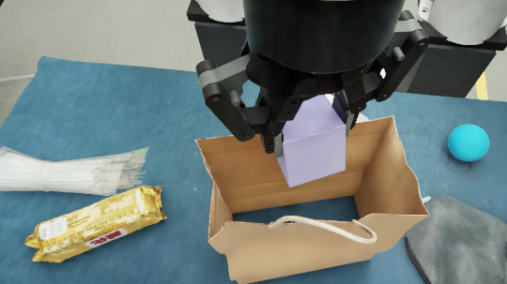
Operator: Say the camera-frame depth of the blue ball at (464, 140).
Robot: About 59.5 cm.
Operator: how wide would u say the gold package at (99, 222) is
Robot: About 6.2 cm.
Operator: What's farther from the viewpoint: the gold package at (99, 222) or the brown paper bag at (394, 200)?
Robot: The gold package.
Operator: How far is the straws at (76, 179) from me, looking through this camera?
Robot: About 55.7 cm.
